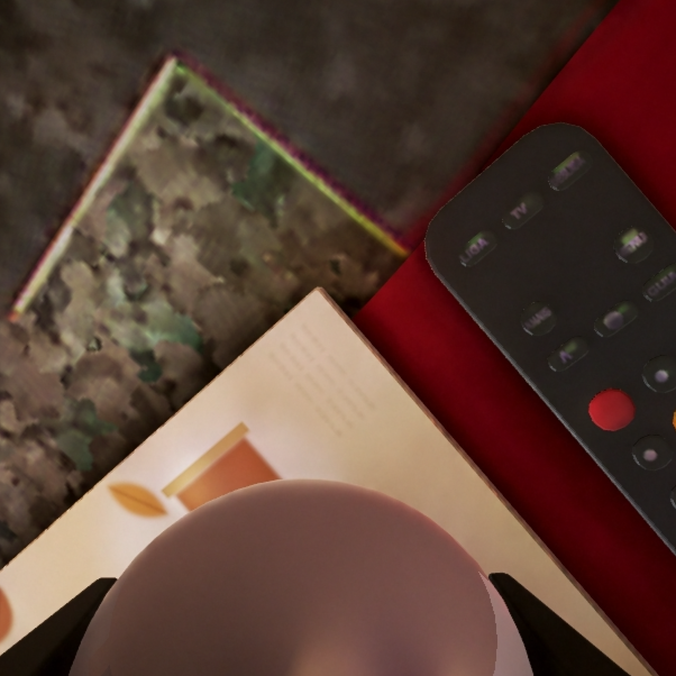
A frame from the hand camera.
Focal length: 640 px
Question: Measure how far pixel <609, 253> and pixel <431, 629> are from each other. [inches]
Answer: 3.5 in

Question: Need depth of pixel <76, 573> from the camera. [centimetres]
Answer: The camera is 17.3 cm from pixel <76, 573>.

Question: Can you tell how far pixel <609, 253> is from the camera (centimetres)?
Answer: The depth is 12.7 cm.

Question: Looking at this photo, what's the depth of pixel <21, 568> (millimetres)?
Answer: Looks like 177 mm.

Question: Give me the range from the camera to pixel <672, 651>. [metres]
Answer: Somewhere near 0.157 m.

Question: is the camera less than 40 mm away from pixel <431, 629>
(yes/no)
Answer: No.

